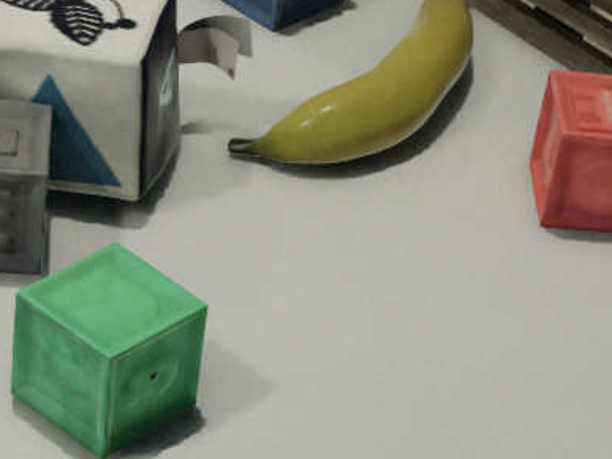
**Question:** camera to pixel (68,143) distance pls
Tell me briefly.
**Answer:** It's roughly 1038 mm from the lens.

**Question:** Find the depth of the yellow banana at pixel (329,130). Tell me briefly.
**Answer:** About 1091 mm.

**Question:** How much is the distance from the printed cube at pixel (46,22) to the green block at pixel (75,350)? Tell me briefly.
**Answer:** Roughly 182 mm.

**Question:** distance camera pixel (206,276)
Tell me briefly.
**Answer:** Estimated at 1031 mm.

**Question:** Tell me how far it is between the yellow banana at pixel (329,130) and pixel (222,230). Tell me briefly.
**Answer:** ~74 mm

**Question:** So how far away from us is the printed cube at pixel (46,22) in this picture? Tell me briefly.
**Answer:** Depth: 1031 mm.

